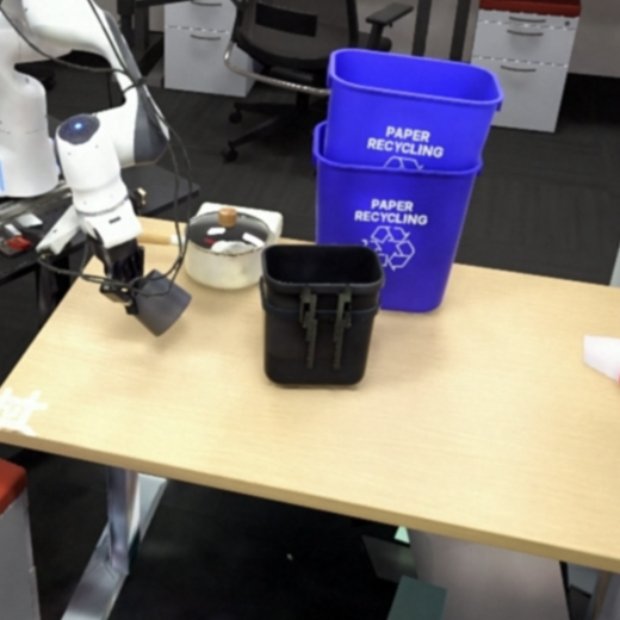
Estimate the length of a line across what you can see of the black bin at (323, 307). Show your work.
Actual size ≈ 18.7 cm
Edges: (323, 244), (323, 357)
Size in pixels = 357 - 244 = 113 px
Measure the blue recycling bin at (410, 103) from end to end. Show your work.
Actual size ≈ 26.8 cm
Edges: (329, 104), (492, 118)
Size in pixels = sqrt((492 - 329)^2 + (118 - 104)^2) = 164 px
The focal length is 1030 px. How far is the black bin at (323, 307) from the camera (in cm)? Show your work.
Depth = focal length * actual size / size in pixels = 1030 * 18.7 / 113 = 170.5 cm
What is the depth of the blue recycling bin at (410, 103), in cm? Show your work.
Depth = focal length * actual size / size in pixels = 1030 * 26.8 / 164 = 168.3 cm
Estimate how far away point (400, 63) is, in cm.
185.4
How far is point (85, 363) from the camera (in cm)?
178.8
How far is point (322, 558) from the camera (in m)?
2.39
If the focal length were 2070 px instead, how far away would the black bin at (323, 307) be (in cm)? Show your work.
Depth = focal length * actual size / size in pixels = 2070 * 18.7 / 113 = 342.6 cm
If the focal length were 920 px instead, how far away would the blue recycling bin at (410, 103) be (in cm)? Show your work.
Depth = focal length * actual size / size in pixels = 920 * 26.8 / 164 = 150.3 cm
